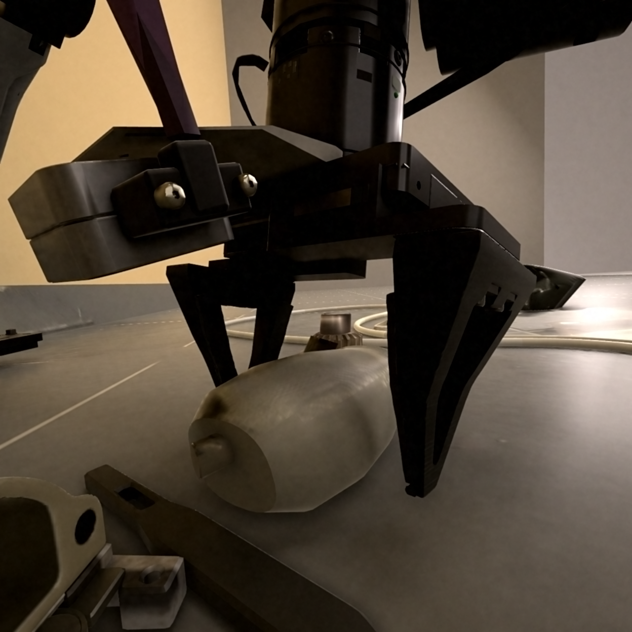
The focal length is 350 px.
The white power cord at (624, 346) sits 30.8 cm from the camera.
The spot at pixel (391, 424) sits 13.8 cm from the camera.
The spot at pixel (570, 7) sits 10.1 cm from the camera.
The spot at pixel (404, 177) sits 9.2 cm from the camera.
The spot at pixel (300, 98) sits 12.2 cm from the camera.
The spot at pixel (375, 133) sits 12.3 cm from the camera.
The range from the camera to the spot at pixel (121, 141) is 7.4 cm.
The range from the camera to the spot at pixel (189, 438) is 11.8 cm.
